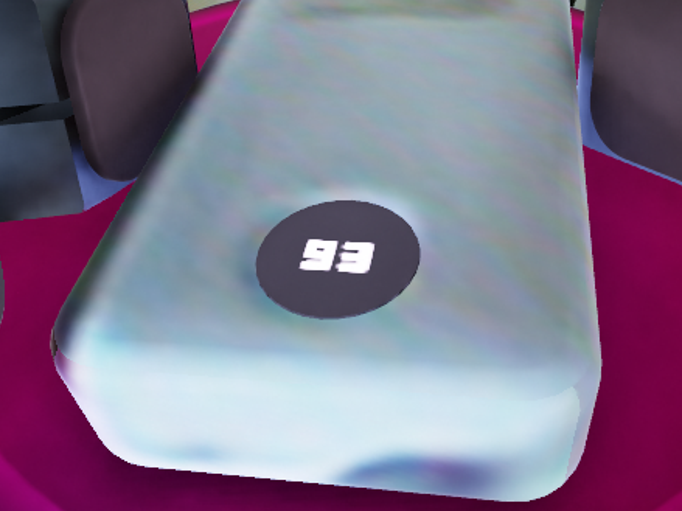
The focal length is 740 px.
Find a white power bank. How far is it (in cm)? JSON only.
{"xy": [452, 314], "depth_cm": 8.7}
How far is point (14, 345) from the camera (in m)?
0.131
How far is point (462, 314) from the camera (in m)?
0.087
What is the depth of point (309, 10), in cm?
14.5
